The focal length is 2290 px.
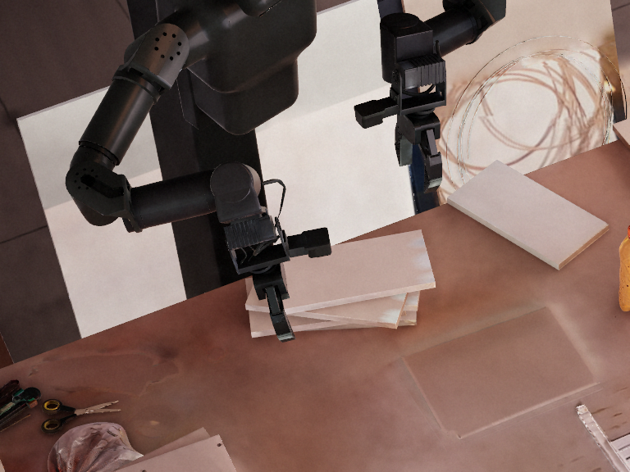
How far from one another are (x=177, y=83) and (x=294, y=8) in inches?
13.61

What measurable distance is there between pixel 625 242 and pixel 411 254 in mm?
424

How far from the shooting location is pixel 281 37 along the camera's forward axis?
4320mm

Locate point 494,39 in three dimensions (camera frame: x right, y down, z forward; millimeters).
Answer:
(434, -476, 5539)

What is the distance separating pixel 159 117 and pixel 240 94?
390 mm

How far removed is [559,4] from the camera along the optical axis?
556.3 cm

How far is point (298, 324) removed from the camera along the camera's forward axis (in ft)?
14.21

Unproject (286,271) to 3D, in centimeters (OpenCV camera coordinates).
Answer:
(-5.4, 6.8, 437.3)

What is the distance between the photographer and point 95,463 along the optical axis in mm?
4118

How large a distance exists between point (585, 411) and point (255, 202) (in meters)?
0.72

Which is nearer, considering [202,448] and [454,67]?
[202,448]

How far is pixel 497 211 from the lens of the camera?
14.835 ft

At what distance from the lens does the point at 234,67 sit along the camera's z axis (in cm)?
427.8

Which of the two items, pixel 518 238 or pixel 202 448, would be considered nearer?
pixel 202 448

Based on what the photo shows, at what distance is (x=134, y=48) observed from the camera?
13.731 ft

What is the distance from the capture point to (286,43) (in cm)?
434.2

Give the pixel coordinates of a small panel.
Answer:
(497,203)

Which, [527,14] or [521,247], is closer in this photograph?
[521,247]
